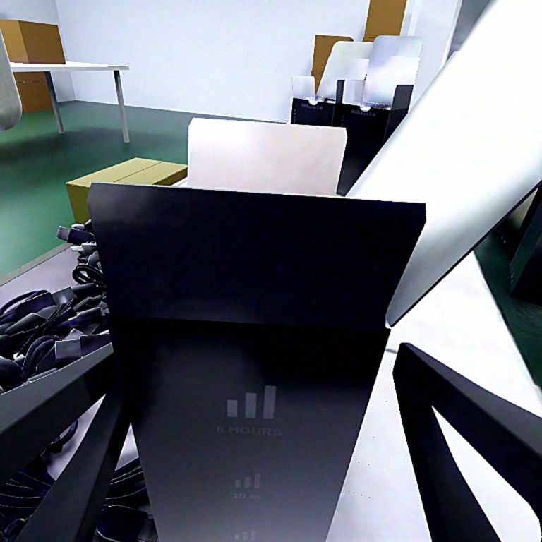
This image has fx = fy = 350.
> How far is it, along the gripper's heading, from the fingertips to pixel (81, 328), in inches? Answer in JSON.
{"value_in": 3.7}
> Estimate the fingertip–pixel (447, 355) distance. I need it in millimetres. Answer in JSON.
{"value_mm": 166}
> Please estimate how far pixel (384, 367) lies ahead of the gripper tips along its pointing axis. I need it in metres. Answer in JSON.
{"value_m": 0.075}
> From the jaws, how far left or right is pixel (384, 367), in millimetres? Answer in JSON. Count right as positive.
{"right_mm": 70}
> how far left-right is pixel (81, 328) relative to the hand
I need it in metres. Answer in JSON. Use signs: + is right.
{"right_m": -0.128}
